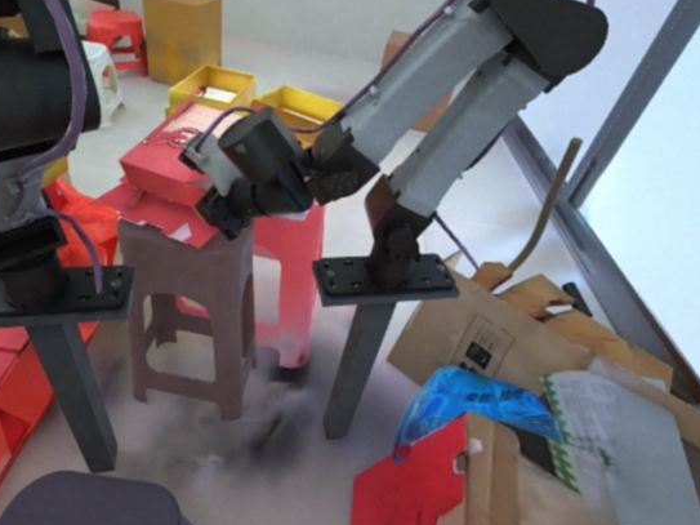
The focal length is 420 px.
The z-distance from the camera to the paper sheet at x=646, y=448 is 70.8 cm.
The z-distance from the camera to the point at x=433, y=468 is 67.9 cm.
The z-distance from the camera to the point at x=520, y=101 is 43.9 cm.
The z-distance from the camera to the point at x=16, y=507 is 51.0 cm.
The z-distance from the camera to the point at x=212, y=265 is 63.2 cm.
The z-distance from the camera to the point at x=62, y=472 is 54.6 cm.
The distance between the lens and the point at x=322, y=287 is 59.9 cm.
